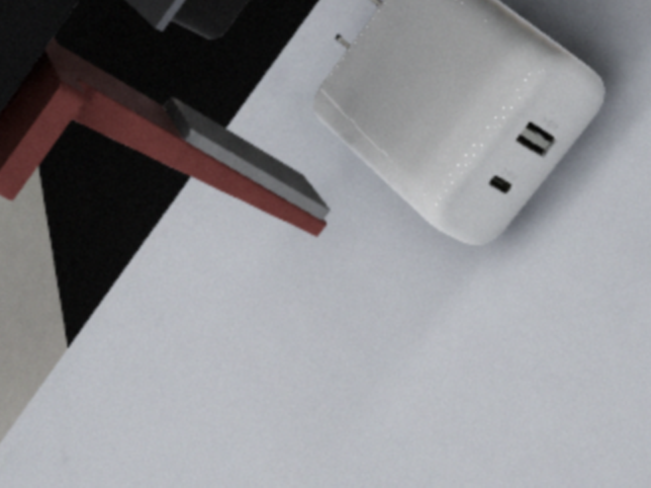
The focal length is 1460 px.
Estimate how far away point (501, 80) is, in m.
0.31
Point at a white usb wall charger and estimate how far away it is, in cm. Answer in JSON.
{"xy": [416, 113], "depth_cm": 32.3}
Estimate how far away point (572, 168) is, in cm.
32.8
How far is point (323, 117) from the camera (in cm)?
34.3
